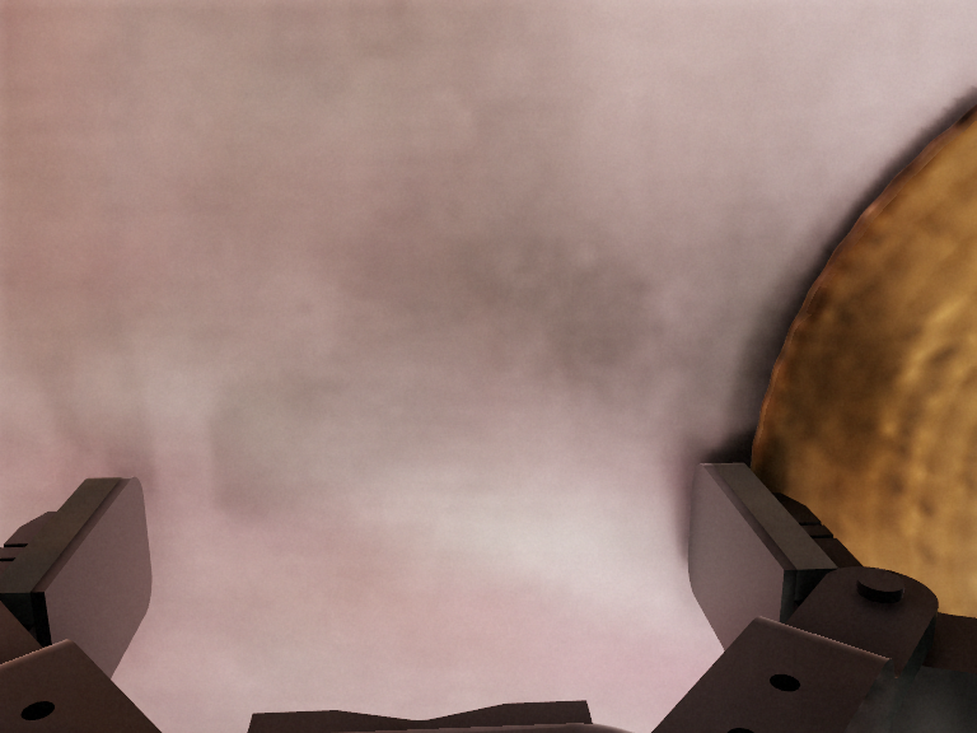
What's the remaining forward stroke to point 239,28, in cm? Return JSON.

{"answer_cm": 0.6}

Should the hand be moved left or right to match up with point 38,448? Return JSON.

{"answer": "left"}

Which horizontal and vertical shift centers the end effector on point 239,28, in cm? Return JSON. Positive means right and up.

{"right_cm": -2.5, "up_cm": 7.4}

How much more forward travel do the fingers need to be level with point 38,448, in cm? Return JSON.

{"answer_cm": 1.3}

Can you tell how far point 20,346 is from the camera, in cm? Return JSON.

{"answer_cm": 15.5}

